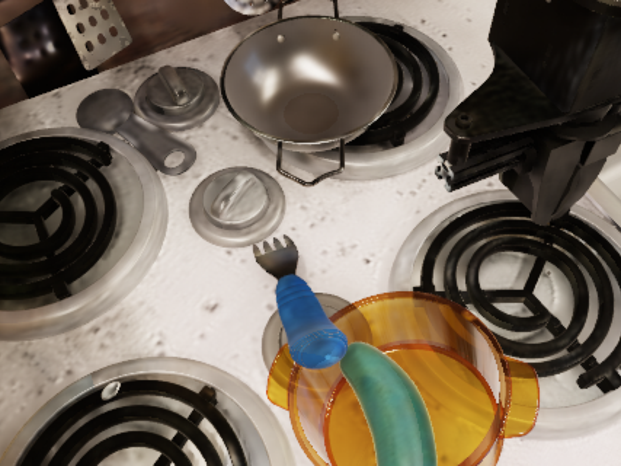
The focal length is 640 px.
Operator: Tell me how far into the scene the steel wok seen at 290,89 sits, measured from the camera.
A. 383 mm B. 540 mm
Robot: A.
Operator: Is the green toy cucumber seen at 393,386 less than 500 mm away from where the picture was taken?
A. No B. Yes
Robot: B.
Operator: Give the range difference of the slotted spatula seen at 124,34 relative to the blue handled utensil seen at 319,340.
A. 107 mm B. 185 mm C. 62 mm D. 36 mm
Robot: A.
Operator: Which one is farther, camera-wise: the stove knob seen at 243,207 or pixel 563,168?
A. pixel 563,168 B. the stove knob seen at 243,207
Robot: B.
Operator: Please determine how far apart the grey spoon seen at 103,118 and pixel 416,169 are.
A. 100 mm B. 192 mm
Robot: B.
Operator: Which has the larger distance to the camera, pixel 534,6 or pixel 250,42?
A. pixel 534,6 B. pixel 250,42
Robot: B.
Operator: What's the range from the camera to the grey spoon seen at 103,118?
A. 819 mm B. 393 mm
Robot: B.
